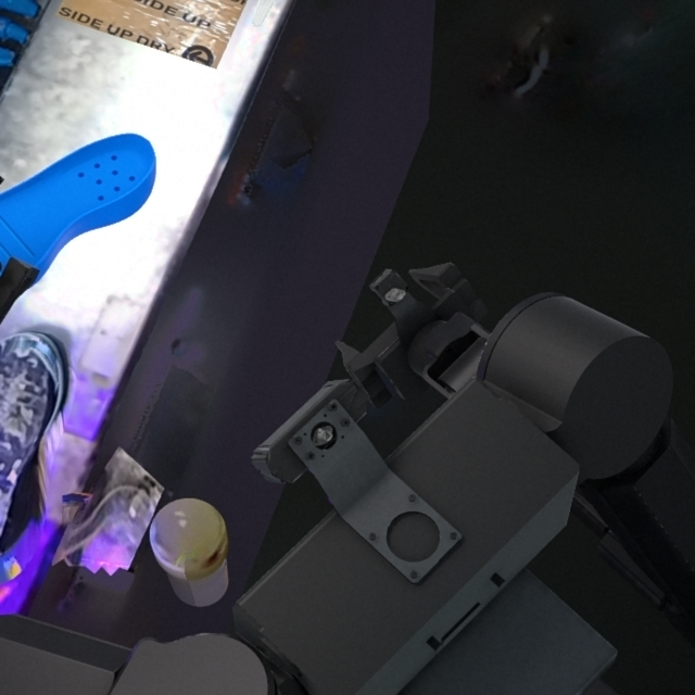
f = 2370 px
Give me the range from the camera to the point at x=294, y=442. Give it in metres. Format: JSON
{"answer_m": 1.73}
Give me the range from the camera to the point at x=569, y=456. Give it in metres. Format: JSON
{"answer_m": 1.79}
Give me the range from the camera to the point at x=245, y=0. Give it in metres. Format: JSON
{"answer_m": 2.46}
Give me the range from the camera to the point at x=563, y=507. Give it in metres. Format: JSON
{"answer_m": 1.83}
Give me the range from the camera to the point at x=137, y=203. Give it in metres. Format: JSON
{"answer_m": 2.23}
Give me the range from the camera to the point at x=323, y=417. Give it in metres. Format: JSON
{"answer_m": 1.75}
